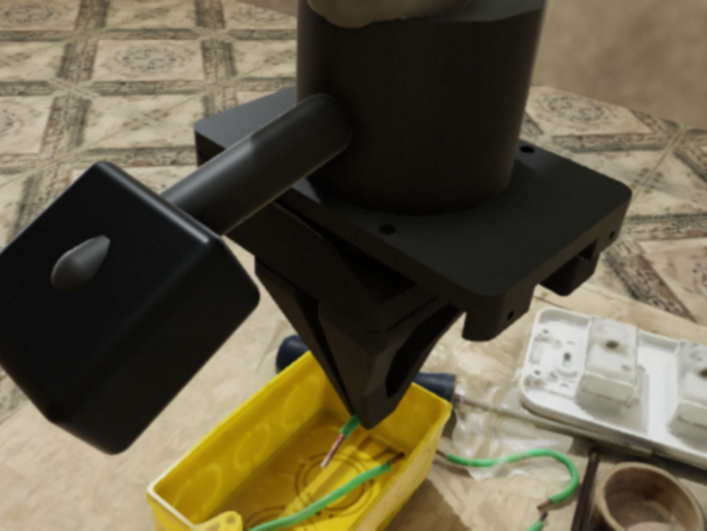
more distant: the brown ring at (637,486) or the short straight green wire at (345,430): brown ring
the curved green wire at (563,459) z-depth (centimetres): 33.2
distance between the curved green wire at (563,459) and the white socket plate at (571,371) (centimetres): 5.7
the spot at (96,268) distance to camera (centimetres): 12.8
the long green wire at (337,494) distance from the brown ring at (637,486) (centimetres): 13.0
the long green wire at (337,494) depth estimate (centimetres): 30.1
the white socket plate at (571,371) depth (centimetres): 37.4
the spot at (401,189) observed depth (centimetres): 16.5
